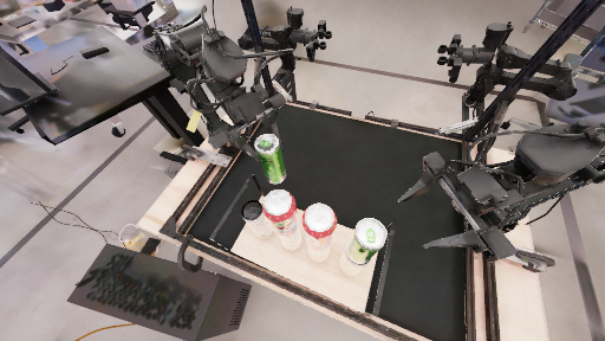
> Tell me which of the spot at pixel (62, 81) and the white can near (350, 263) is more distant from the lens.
The spot at pixel (62, 81).
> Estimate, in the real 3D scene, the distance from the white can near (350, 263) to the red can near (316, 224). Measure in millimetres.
159 mm.
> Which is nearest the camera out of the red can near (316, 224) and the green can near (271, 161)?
The red can.
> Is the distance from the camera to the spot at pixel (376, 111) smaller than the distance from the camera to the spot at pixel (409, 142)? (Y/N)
N.
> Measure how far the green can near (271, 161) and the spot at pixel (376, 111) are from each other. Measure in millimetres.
1973 mm.
